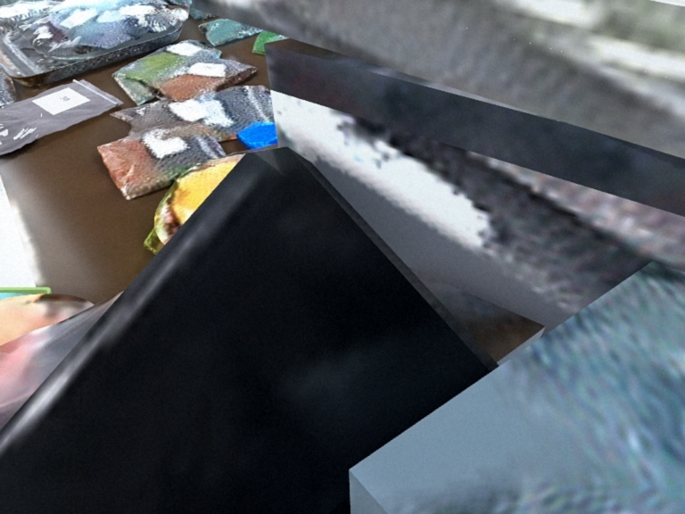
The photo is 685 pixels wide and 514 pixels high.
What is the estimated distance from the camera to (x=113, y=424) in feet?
0.401

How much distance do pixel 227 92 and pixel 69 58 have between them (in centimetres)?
15.2

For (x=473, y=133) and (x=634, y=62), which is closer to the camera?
(x=634, y=62)

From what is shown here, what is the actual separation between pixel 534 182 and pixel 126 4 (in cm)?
42.8

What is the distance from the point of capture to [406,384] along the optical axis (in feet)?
0.300

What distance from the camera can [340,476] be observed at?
0.296 feet

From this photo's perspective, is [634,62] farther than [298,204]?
No

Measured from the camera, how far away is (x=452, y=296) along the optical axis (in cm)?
13.0

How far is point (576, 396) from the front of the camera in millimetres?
76

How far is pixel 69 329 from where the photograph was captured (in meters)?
0.170

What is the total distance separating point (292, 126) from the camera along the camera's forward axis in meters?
0.126

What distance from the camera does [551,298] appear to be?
11.7 centimetres

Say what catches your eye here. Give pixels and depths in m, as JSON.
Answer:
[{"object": "reddish-brown packet", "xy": [144, 155], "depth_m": 0.271}, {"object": "olive packet", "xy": [132, 79], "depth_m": 0.337}]

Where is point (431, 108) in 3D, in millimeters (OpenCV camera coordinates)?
(19, -32, 100)

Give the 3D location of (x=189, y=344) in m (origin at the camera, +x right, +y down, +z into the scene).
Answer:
(-0.039, 0.022, 0.119)

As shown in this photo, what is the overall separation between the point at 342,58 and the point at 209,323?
0.072 metres

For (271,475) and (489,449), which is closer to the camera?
(489,449)

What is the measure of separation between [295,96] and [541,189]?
6.3cm
